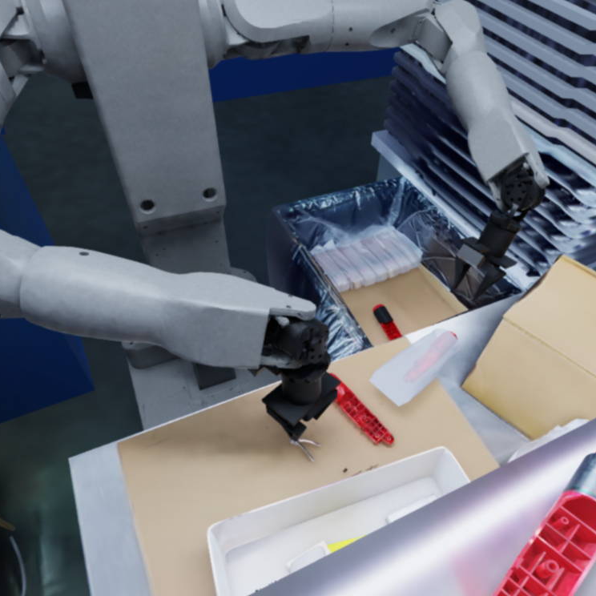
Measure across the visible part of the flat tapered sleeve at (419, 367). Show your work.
True size: about 7.9 cm
Endpoints: (404, 349), (431, 381)
Size in pixels = sqrt((431 - 404)^2 + (381 - 349)^2) = 42 px
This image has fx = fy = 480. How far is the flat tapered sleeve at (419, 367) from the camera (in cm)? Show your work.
Distance from the camera = focal length * true size / size in pixels = 480 * 7.9 / 42 = 90.3 cm
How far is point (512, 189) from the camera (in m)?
0.826
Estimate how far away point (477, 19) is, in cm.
96.9
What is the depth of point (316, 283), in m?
1.150
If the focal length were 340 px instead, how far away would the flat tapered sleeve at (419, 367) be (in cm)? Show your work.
Distance from the camera = focal length * true size / size in pixels = 340 * 7.9 / 42 = 64.0 cm
